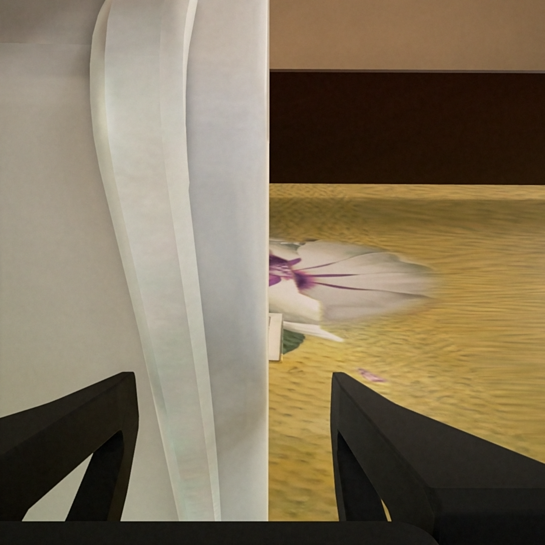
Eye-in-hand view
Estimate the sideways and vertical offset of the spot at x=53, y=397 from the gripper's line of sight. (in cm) 4.9 cm left / 1.4 cm down
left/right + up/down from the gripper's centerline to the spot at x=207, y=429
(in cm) 0.7 cm left / 1.3 cm down
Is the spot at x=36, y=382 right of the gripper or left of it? left
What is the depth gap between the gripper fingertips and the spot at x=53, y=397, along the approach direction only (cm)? about 2.1 cm
